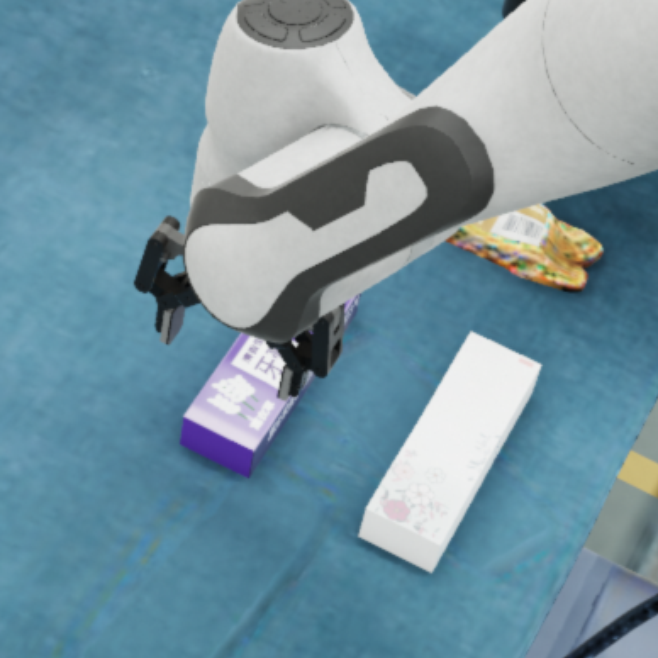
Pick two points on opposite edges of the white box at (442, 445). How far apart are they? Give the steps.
Actual size: about 6.1 cm
Edges: (414, 430), (487, 471)
Size in pixels = sqrt((487 - 414)^2 + (471 - 430)^2) = 84 px
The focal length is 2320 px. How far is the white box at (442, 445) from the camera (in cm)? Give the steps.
Depth = focal length * actual size / size in pixels = 2320 * 6.1 / 84 = 168.5 cm
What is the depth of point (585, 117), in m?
1.11
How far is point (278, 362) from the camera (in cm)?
172.6
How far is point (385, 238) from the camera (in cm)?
121.6
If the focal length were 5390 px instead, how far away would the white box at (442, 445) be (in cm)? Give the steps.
Depth = focal length * actual size / size in pixels = 5390 * 6.1 / 84 = 391.4 cm
